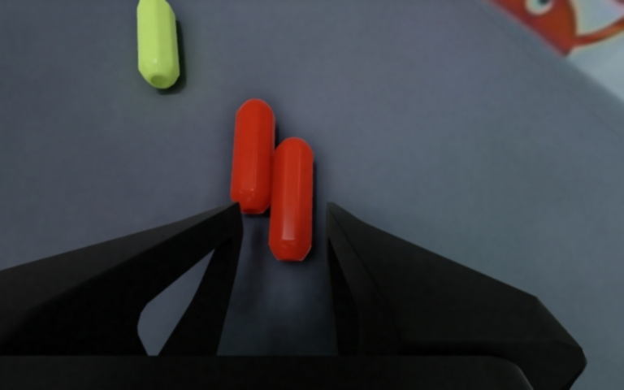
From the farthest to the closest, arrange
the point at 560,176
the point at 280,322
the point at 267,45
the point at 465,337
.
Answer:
the point at 267,45 > the point at 560,176 > the point at 280,322 > the point at 465,337

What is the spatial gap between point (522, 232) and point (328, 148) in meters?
0.099

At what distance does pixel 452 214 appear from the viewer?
0.132m

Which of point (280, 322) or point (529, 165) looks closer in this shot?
point (280, 322)

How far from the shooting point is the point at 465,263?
0.409 feet

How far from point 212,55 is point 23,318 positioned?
163 mm

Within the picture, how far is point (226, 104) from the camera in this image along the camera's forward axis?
15.1 cm

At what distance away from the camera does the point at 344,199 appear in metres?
0.134

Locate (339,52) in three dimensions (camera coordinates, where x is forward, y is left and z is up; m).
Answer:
(0.161, -0.016, 0.083)

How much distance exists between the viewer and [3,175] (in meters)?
0.138

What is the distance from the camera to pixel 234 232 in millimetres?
97

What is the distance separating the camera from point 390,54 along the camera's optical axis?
161 mm

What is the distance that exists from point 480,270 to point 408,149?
6.5 centimetres

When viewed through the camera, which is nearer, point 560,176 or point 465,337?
point 465,337

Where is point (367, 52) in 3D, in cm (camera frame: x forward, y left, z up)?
(16.1, -3.2, 8.3)

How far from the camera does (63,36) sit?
16.5 cm

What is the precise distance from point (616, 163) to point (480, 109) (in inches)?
2.76

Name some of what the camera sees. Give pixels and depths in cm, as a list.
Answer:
- red stick (296, 163): 12.0 cm
